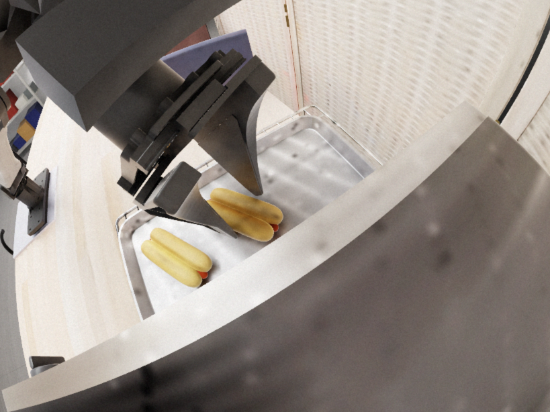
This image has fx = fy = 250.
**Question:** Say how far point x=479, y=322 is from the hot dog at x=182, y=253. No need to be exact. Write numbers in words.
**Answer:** twenty-one centimetres

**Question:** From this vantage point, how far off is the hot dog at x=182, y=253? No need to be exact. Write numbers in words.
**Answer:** twenty centimetres

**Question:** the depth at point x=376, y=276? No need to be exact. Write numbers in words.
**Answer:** nine centimetres

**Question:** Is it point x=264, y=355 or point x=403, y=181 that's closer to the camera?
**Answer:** point x=264, y=355

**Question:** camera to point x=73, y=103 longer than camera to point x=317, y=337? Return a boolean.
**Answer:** false

